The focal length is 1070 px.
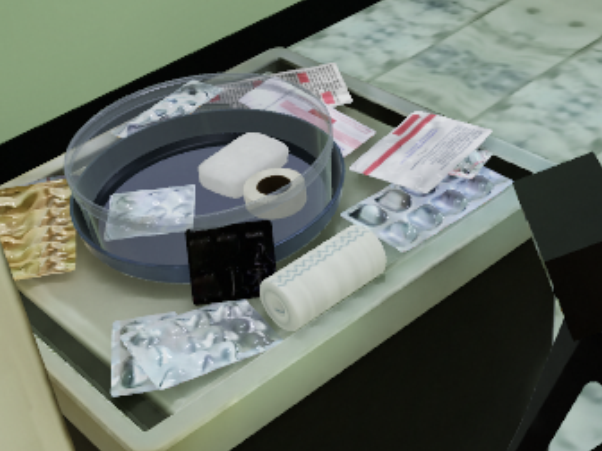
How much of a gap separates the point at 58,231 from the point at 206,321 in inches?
6.50

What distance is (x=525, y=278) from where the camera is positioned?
2.617 ft

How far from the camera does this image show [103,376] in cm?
66.8

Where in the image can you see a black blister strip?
[219, 262]

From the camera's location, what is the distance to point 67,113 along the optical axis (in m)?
2.409

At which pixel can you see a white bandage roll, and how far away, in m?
(346, 274), 0.669 m

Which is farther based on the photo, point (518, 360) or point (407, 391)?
point (518, 360)

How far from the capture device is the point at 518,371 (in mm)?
848

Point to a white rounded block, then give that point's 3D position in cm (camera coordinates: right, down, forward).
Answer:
(237, 154), at (-4.8, -5.3, 80.1)

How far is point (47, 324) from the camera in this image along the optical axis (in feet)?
2.344

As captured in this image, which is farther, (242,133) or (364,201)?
(242,133)

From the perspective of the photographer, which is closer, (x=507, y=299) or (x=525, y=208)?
(x=525, y=208)

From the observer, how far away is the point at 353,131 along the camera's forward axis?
2.739 ft

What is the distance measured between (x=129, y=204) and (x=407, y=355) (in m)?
0.231

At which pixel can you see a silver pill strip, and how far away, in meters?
(185, 349), 0.651 meters

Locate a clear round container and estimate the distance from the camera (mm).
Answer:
(106, 156), 811 mm

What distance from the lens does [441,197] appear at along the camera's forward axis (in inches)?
29.96

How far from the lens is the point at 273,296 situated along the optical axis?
661mm

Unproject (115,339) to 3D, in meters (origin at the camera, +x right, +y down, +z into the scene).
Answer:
(-0.118, 0.073, 0.679)

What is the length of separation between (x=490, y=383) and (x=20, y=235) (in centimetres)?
37.2

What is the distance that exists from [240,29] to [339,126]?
6.103 ft

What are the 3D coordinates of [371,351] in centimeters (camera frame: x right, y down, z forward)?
(4.7, 8.3, 70.3)
